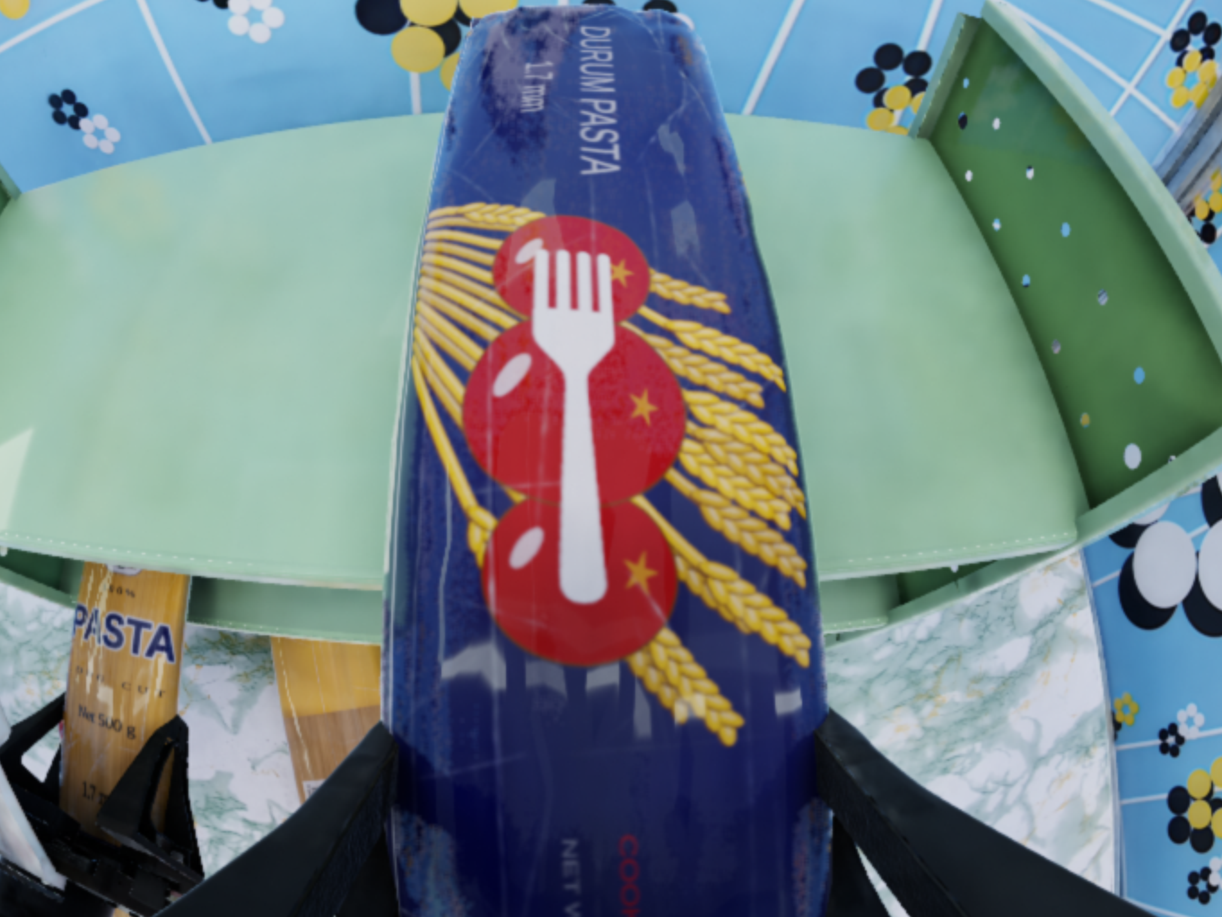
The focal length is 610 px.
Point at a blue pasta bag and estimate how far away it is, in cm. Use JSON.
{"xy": [571, 467], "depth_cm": 8.9}
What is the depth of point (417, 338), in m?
0.11
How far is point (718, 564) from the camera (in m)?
0.09
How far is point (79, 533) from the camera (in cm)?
14.3
